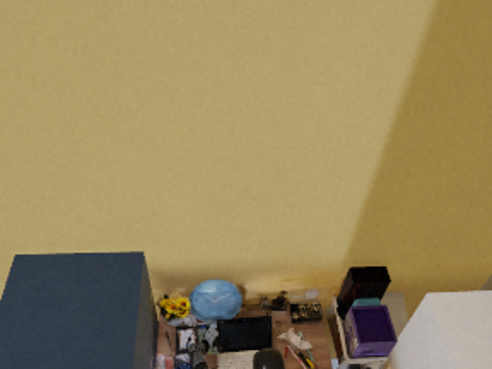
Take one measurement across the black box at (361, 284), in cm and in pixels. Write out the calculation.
Actual size: about 27.0 cm
Endpoints: (338, 294), (389, 274)
Size in the image = sqrt((389 - 338)^2 + (294 - 274)^2) = 55 px
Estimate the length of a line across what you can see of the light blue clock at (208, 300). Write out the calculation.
Actual size: about 25.1 cm
Endpoints: (189, 300), (242, 300)
Size in the image = 242 - 189 = 53 px
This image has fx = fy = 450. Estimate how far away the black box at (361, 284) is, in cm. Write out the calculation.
Distance from the camera = focal length * actual size / size in the image = 450 * 27.0 / 55 = 220.9 cm
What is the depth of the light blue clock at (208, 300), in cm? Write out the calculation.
Distance from the camera = focal length * actual size / size in the image = 450 * 25.1 / 53 = 213.1 cm
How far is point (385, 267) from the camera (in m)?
2.065
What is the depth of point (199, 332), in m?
2.144
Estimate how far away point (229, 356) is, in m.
2.058
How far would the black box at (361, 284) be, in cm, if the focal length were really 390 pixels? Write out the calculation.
Distance from the camera = focal length * actual size / size in the image = 390 * 27.0 / 55 = 191.5 cm
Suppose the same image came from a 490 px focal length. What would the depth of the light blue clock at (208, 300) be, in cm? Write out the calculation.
Distance from the camera = focal length * actual size / size in the image = 490 * 25.1 / 53 = 232.1 cm
